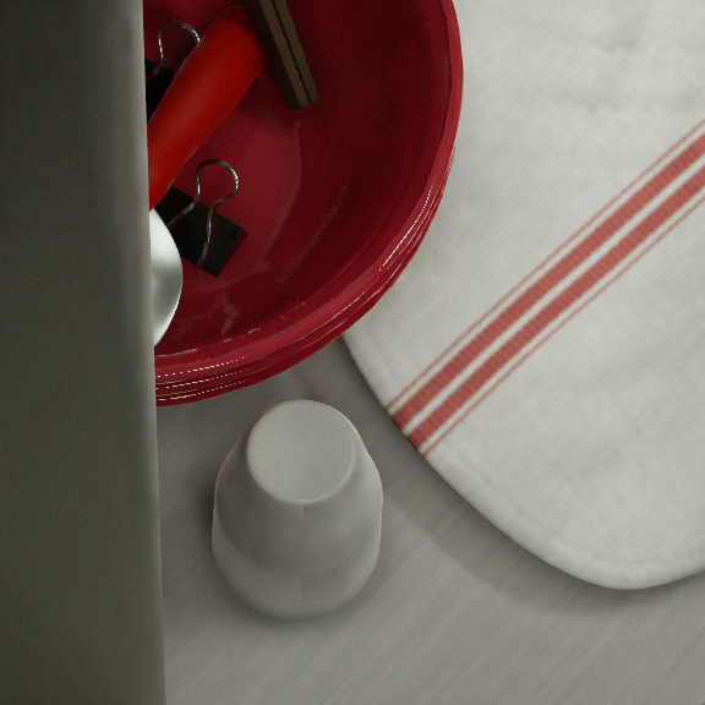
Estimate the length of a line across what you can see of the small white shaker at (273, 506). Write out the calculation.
Real size ≈ 4.0 cm
Endpoints: (214, 503), (381, 514)
Size in pixels = sqrt((381 - 214)^2 + (514 - 503)^2) = 167 px
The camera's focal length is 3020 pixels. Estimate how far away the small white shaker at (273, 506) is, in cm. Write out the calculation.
Depth = focal length * real size / size in pixels = 3020 * 4.0 / 167 = 72.3 cm
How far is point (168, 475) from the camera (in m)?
0.76
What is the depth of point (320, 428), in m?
0.69
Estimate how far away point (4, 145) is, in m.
0.24
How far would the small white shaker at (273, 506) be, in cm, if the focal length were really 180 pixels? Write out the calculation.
Depth = focal length * real size / size in pixels = 180 * 4.0 / 167 = 4.3 cm
